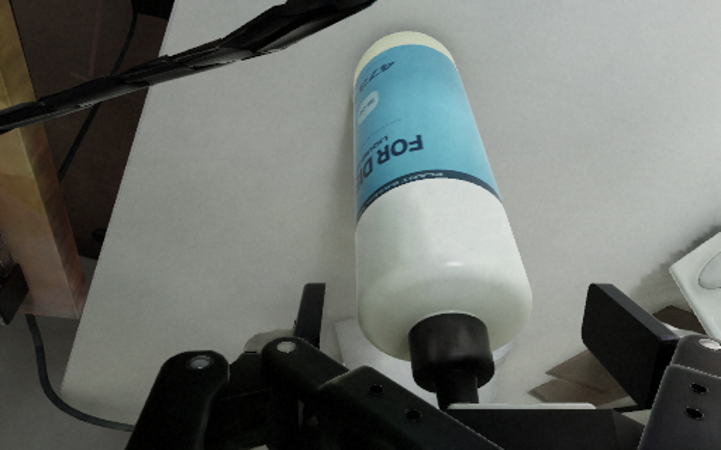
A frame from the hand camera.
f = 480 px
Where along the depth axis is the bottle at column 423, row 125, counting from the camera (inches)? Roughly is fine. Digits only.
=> 8
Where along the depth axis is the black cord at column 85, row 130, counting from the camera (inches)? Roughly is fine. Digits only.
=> 27
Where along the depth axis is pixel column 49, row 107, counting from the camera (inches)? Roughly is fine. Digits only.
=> 5
